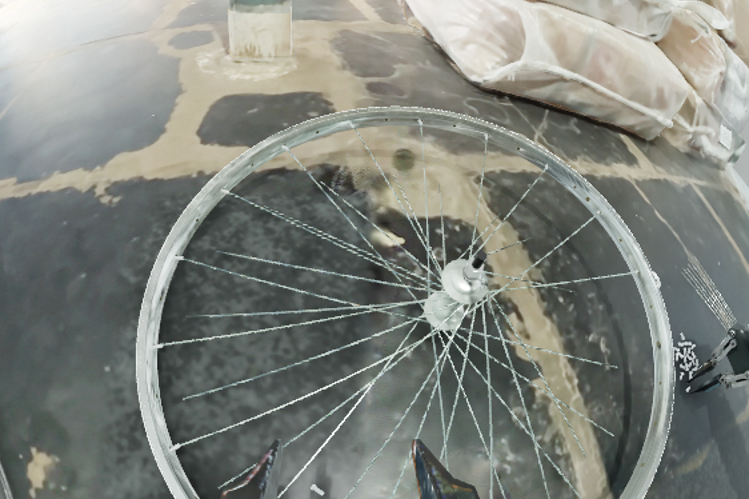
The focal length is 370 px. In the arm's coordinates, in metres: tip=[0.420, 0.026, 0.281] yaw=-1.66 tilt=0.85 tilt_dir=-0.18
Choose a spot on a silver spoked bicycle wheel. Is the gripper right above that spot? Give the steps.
Silver spoked bicycle wheel: pixel (461, 272)
Going straight down, the gripper lands at: (316, 469)
Gap right in the image ≈ 0.109 m
Gap up in the image ≈ 0.144 m
Image right, in the arm's axes = (cos(yaw), sin(yaw)) = (cos(-1.66), sin(-1.66)) = (-0.089, -0.996)
Image up, in the arm's axes = (-sin(yaw), cos(yaw)) = (0.996, -0.089)
Move = gap right × image right + gap up × image up = 0.109 × (-0.089, -0.996) + 0.144 × (0.996, -0.089) = (0.134, -0.121) m
Target = tip + move = (0.420, 0.026) + (0.134, -0.121) = (0.554, -0.095) m
Length of the move = √(0.134² + (-0.121)²) = 0.181 m
Lined up (within 0.02 m)? 0.181 ≥ 0.02, so no
